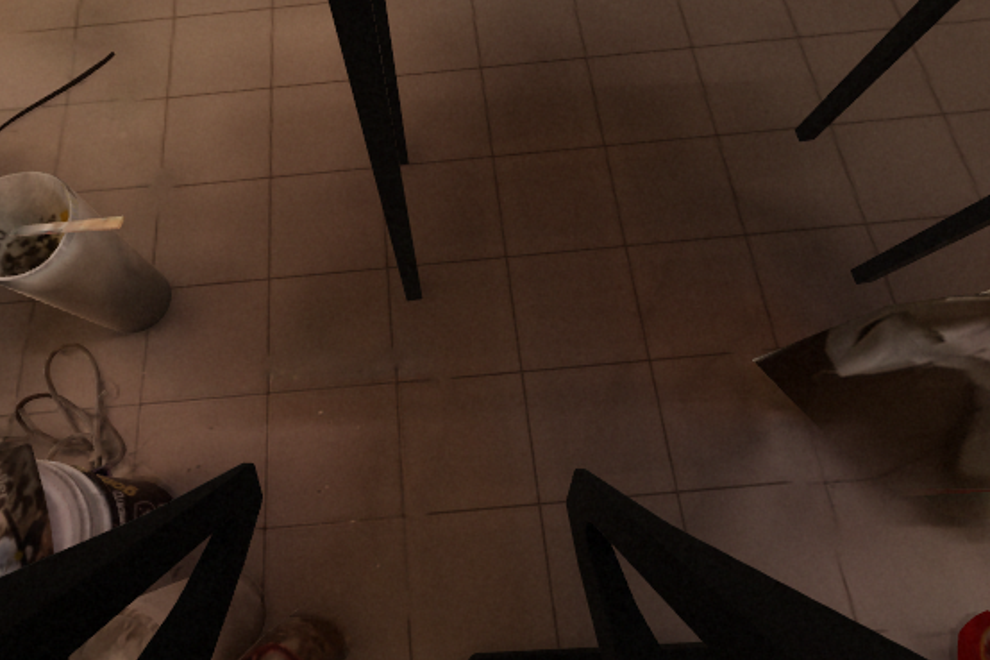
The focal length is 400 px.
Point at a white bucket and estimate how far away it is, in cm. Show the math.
Location: (72, 260)
Edge pixels: (38, 300), (79, 196)
Apparent size = √((79 − 38)² + (300 − 196)²) = 112 px
Actual size ≈ 21.9 cm
Depth = focal length × actual size / apparent size = 400 × 21.9 / 112 = 78.2 cm
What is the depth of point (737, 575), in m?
0.065
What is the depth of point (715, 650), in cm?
6.1
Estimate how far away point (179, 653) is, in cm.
8.6
